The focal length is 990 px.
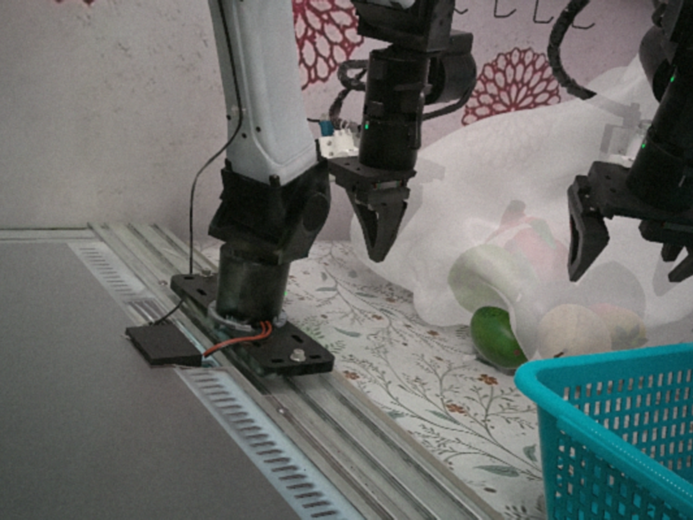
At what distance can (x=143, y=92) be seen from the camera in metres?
1.075

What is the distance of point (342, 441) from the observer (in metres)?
0.729

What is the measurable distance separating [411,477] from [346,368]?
0.563 feet

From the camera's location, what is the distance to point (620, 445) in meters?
0.561

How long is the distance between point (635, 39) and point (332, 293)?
0.692 m

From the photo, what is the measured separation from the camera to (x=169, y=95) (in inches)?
42.99

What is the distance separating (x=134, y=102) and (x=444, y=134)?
0.436 meters

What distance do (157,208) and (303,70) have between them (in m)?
0.238

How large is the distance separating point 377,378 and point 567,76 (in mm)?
306

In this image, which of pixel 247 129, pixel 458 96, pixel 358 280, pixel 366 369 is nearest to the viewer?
pixel 247 129

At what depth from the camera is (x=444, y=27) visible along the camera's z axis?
0.893 m

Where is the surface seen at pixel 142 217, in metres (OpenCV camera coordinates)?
(-0.234, -0.048, 1.126)

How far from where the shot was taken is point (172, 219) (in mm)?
1147

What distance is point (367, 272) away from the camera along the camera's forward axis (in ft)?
3.616

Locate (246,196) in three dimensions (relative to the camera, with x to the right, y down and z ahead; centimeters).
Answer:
(-8.3, -5.3, 82.1)

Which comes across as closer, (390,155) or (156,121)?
(390,155)

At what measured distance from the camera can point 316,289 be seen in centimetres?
102.3

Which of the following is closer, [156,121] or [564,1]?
[156,121]

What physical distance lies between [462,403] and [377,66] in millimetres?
312

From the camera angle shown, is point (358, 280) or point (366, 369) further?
point (358, 280)

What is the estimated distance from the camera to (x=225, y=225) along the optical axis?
33.63 inches

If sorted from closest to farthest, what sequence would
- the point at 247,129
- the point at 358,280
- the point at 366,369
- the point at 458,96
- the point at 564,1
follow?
1. the point at 247,129
2. the point at 366,369
3. the point at 458,96
4. the point at 358,280
5. the point at 564,1

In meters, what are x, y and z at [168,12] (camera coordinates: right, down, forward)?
(-0.192, -0.266, 1.056)
